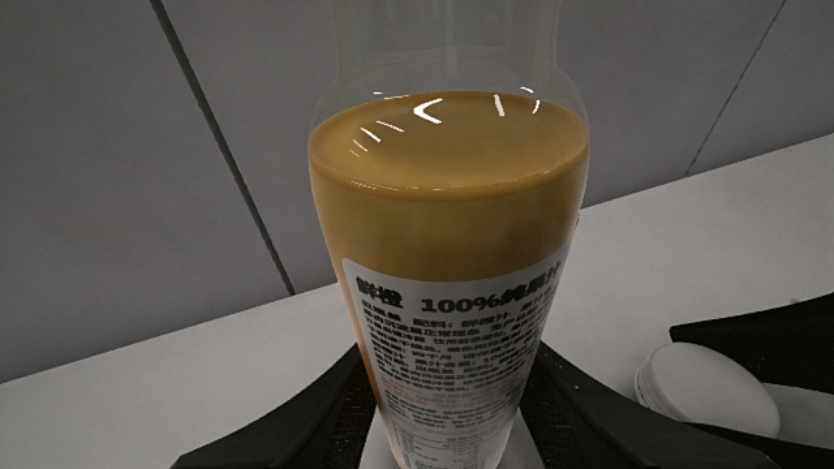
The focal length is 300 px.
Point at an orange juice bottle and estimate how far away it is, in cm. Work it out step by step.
Pixel: (451, 325)
Edge pixels: (323, 234), (574, 234)
Size in the image = 574 - 323 = 251 px
Real size ≈ 4.1 cm
Distance from the camera = focal length * real size / size in the image = 300 * 4.1 / 251 = 4.9 cm
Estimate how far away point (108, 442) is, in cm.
15.4
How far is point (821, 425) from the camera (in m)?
0.140
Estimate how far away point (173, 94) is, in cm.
13.8
